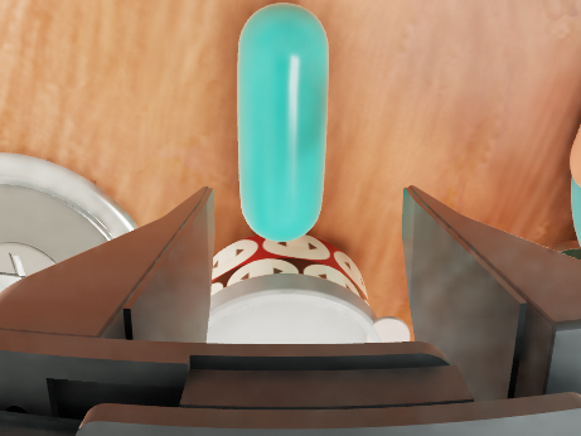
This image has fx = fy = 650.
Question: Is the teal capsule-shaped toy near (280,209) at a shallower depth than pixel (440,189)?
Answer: yes

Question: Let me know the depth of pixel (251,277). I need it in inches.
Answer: 8

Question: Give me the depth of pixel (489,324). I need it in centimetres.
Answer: 9

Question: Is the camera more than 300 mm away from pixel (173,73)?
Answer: no

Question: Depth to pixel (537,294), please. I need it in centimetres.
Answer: 8

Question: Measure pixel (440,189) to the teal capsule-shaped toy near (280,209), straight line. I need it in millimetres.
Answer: 61

